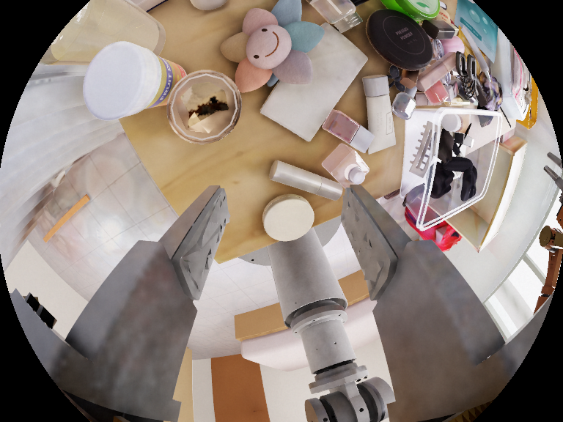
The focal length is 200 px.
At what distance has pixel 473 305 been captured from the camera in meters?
0.017

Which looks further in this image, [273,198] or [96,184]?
[96,184]

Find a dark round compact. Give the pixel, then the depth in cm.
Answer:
(410, 49), 13.7 cm

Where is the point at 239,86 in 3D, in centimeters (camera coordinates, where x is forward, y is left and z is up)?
(16.3, 4.1, 12.2)

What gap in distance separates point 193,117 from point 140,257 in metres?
0.139

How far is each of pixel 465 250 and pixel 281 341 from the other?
167.0 centimetres

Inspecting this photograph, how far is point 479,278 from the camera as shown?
0.866 m

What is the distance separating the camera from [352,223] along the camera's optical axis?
0.062 m

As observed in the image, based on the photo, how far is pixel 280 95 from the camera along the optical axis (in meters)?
0.187

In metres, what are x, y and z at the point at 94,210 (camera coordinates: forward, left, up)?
(0.875, 1.226, 0.002)

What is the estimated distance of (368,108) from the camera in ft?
0.681

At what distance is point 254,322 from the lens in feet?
5.301

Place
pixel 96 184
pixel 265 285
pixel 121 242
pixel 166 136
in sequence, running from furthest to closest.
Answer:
pixel 265 285 → pixel 121 242 → pixel 96 184 → pixel 166 136

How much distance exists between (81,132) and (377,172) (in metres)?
0.674

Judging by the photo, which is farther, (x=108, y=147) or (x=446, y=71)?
(x=108, y=147)

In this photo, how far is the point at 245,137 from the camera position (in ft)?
0.708

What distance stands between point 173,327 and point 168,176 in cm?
23.4

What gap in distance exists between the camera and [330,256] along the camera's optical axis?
1482 mm
